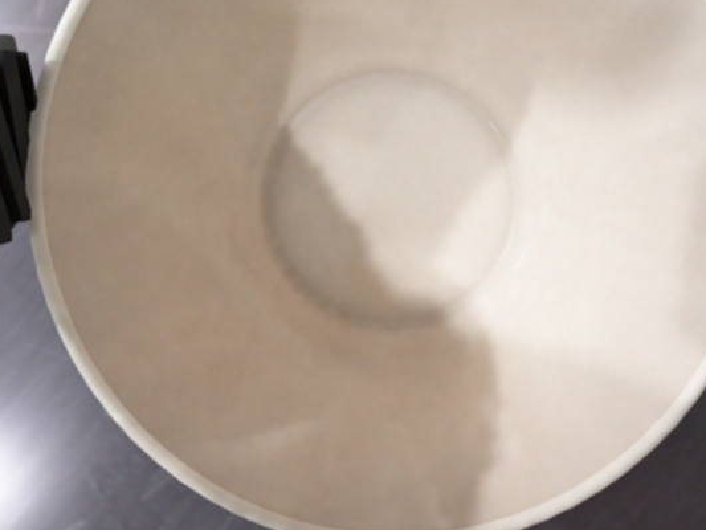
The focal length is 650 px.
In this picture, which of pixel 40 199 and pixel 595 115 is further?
pixel 595 115

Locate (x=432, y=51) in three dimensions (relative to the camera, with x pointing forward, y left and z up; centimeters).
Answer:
(11.8, -1.5, 3.9)

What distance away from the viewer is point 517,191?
0.401 ft

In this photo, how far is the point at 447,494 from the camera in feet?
0.292

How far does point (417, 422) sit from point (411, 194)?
43mm

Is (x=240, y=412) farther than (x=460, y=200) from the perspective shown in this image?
No

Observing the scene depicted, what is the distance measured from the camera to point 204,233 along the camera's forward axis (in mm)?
115

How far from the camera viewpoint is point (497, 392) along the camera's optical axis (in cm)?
10.7

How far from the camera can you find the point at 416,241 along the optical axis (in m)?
0.124

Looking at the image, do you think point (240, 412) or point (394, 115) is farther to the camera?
point (394, 115)

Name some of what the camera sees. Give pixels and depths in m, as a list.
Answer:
- small cream bowl (270, 167): 0.124 m

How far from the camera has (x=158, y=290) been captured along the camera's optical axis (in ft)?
0.333

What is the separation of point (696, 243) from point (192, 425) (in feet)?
0.240

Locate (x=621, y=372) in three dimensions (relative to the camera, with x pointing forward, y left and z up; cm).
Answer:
(9.1, -3.8, -1.5)

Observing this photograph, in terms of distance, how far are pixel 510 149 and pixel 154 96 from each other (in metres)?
0.064

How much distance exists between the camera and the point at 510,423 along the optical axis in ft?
0.325

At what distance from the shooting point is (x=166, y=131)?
10.5 cm

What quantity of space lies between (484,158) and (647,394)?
2.15 inches
